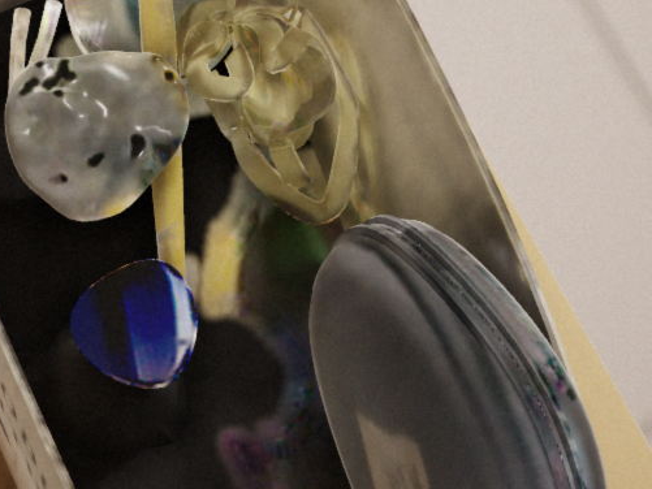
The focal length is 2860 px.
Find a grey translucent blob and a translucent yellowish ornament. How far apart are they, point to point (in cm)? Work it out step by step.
Grey translucent blob: at (72, 137), depth ~ 58.8 cm
Translucent yellowish ornament: at (276, 94), depth ~ 59.6 cm
Gap across the image ~ 4.3 cm
Depth gap = 59.6 - 58.8 = 0.8 cm
Total distance = sqrt(gap across the image**2 + depth gap**2) = sqrt(4.3**2 + 0.8**2) = 4.4 cm
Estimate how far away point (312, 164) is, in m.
0.618
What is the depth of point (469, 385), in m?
0.513
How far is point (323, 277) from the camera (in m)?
0.551
